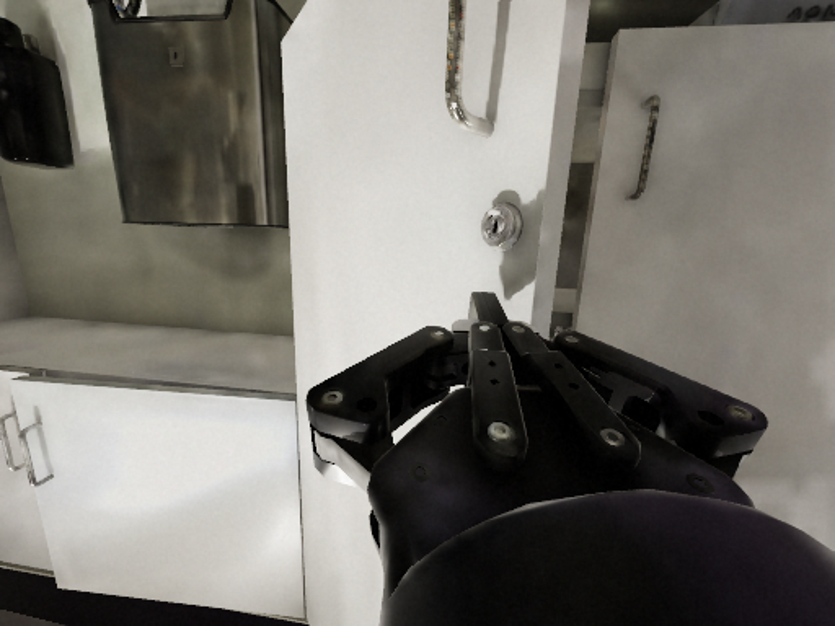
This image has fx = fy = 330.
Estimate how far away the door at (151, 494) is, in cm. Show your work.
True span: about 49.2 cm
Edges: (32, 486), (301, 506)
Apparent span = sqrt((301 - 32)^2 + (506 - 486)^2) = 270 px
Depth = focal length * true span / apparent span = 330 * 49.2 / 270 = 60.1 cm
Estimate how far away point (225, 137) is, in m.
0.574
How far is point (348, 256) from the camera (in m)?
0.323
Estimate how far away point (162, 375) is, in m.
0.588
